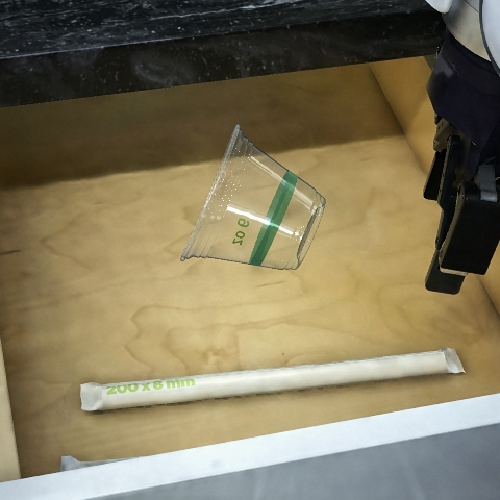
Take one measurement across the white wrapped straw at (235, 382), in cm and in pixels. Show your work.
Actual size ≈ 23.8 cm
Endpoints: (81, 398), (459, 360)
Apparent size = √((459 - 81)² + (398 - 360)²) = 380 px
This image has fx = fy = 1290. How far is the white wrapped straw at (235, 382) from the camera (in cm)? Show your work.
Distance from the camera = focal length · actual size / apparent size = 1290 · 23.8 / 380 = 80.8 cm
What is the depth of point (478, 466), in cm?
68.7
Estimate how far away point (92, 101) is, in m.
1.008
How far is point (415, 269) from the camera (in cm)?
88.6
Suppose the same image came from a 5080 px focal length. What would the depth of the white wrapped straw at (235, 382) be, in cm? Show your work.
Distance from the camera = focal length · actual size / apparent size = 5080 · 23.8 / 380 = 318.2 cm
